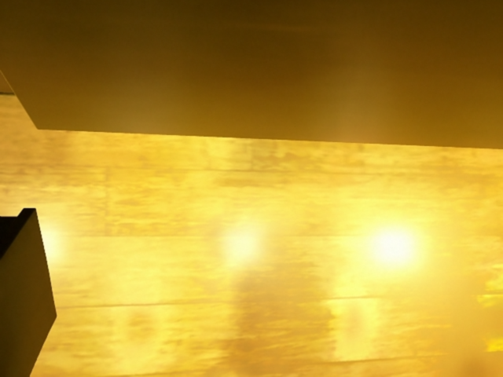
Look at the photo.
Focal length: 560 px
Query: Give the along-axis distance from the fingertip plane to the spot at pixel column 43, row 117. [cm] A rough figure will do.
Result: 5 centimeters
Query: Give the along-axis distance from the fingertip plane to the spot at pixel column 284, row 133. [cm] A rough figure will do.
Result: 7 centimeters
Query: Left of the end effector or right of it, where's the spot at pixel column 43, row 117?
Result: Left
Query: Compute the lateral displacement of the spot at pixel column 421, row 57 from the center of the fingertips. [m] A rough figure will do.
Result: Right by 0.02 meters
